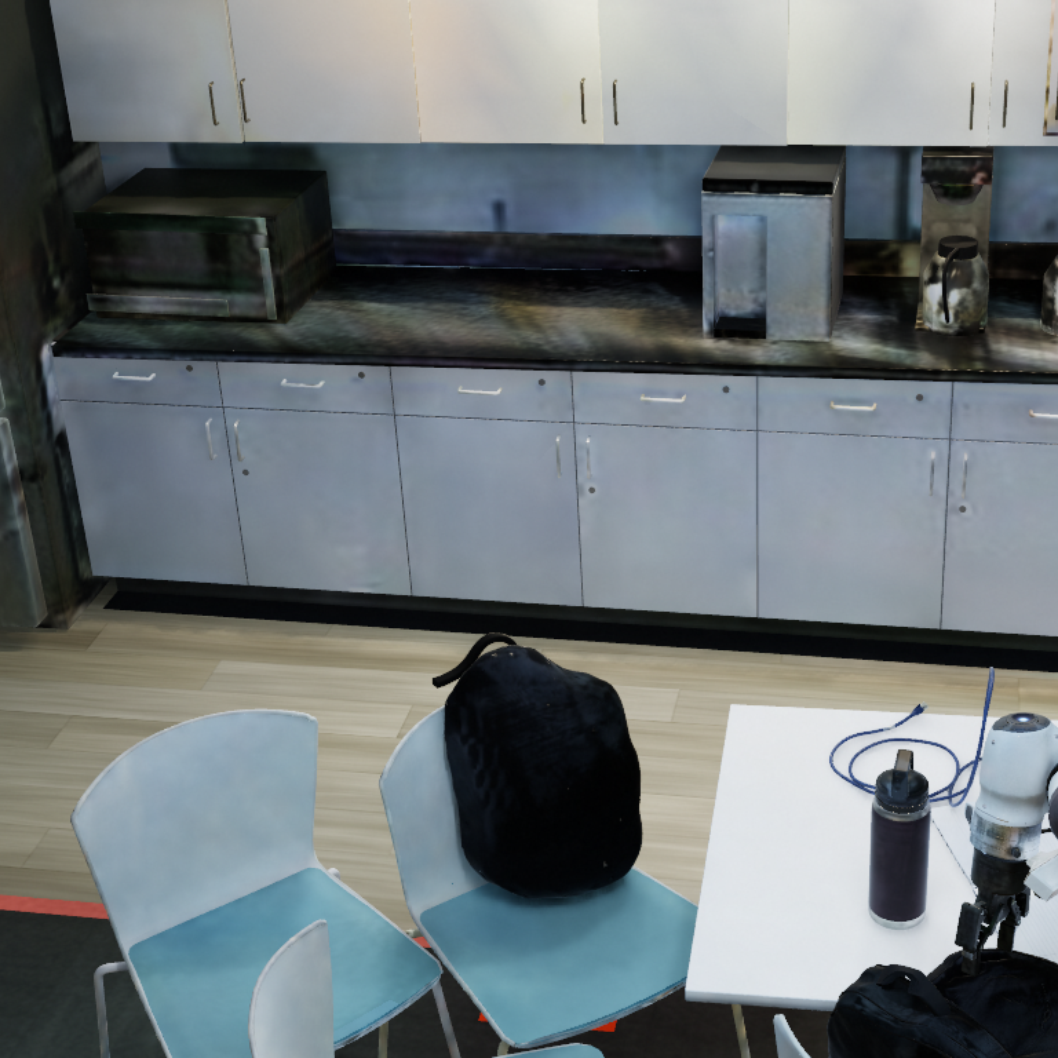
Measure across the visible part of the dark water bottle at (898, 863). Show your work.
Actual size: about 8.5 cm
Opposite edges: (869, 863), (928, 865)
Apparent size = sqrt((928 - 869)^2 + (865 - 863)^2) = 59 px
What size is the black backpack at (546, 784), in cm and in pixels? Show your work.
Actual size: about 44.4 cm
Opposite edges: (522, 646), (566, 896)
Apparent size = sqrt((566 - 522)^2 + (896 - 646)^2) = 254 px
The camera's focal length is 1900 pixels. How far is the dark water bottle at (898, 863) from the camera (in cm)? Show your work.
Distance = focal length * actual size / apparent size = 1900 * 8.5 / 59 = 273.7 cm
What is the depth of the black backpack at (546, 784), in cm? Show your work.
Distance = focal length * actual size / apparent size = 1900 * 44.4 / 254 = 332.1 cm
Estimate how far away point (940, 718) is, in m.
3.319
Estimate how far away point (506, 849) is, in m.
3.284
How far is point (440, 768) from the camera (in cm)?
330.9
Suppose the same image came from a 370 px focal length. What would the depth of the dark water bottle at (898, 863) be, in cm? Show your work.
Distance = focal length * actual size / apparent size = 370 * 8.5 / 59 = 53.3 cm
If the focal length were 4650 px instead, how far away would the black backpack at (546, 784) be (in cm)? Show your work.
Distance = focal length * actual size / apparent size = 4650 * 44.4 / 254 = 812.8 cm
